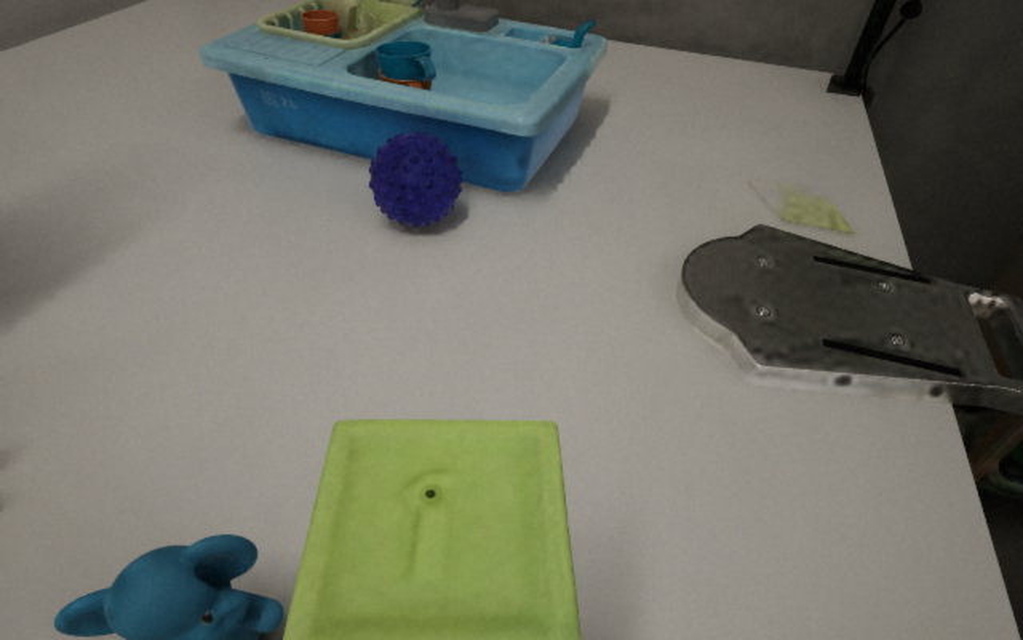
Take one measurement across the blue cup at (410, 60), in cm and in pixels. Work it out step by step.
Actual size ~ 5.5 cm
Opposite edges: (379, 60), (431, 60)
Size in pixels = 431 - 379 = 52 px
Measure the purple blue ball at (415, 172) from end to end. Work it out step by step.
Actual size ~ 8.5 cm
Opposite edges: (415, 131), (415, 226)
Size in pixels = 226 - 131 = 95 px
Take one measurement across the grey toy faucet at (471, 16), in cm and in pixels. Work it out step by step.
Actual size ~ 8.8 cm
Opposite edges: (425, 9), (498, 21)
Size in pixels = sqrt((498 - 425)**2 + (21 - 9)**2) = 74 px
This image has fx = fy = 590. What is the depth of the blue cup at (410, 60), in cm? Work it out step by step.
Distance from the camera = focal length * actual size / size in pixels = 590 * 5.5 / 52 = 62.4 cm
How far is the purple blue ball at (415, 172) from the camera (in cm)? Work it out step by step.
Distance from the camera = focal length * actual size / size in pixels = 590 * 8.5 / 95 = 52.8 cm
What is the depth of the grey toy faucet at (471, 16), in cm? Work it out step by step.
Distance from the camera = focal length * actual size / size in pixels = 590 * 8.8 / 74 = 70.2 cm
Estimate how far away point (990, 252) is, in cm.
113.4
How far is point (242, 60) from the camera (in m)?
0.608
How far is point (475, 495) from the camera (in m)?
0.129
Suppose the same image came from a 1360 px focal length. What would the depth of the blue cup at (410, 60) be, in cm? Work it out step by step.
Distance from the camera = focal length * actual size / size in pixels = 1360 * 5.5 / 52 = 143.8 cm
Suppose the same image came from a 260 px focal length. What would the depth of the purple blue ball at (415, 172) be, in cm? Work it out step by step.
Distance from the camera = focal length * actual size / size in pixels = 260 * 8.5 / 95 = 23.3 cm
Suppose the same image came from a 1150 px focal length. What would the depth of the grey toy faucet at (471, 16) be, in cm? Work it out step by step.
Distance from the camera = focal length * actual size / size in pixels = 1150 * 8.8 / 74 = 136.8 cm
